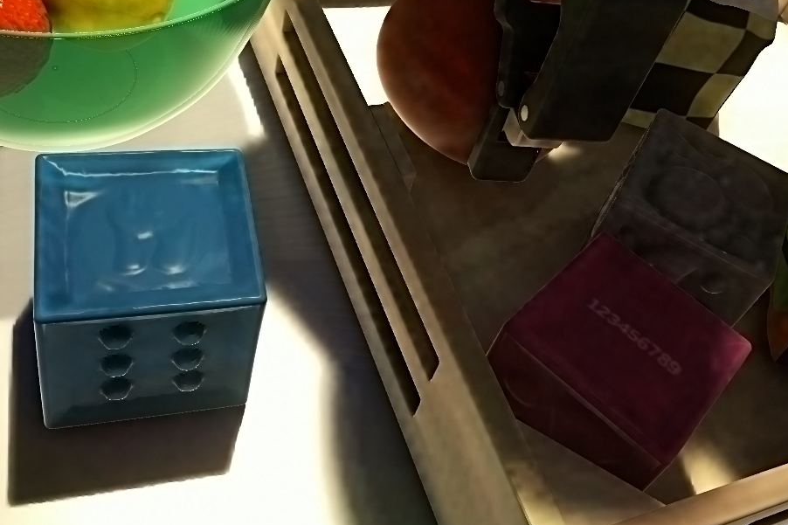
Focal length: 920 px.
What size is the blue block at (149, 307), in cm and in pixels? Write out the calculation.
True span ~ 7.4 cm
Endpoints: (145, 151), (153, 416)
Span in the image = sqrt((153 - 145)**2 + (416 - 151)**2) = 265 px
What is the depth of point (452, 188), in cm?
34.7
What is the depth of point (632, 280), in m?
0.270
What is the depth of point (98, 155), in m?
0.250
